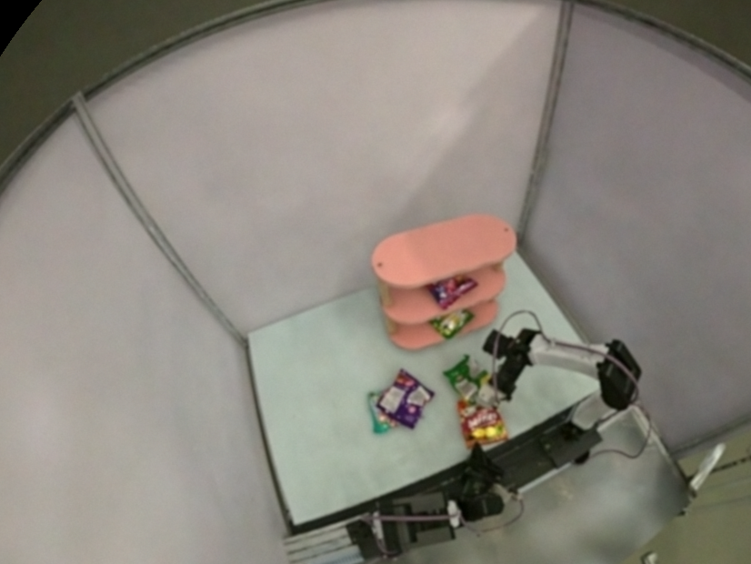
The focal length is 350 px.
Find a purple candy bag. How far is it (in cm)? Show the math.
Position in the image: (411, 404)
Edges: (389, 388), (421, 411)
Apparent size = sqrt((421 - 389)^2 + (411 - 388)^2) = 39 px
Physical size: about 12.0 cm
Depth = focal length * physical size / apparent size = 350 * 12.0 / 39 = 107.7 cm
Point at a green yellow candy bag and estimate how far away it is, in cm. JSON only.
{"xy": [471, 383], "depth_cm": 103.5}
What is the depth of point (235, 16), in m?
0.394
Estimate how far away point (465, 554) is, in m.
0.808
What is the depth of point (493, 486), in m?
0.823
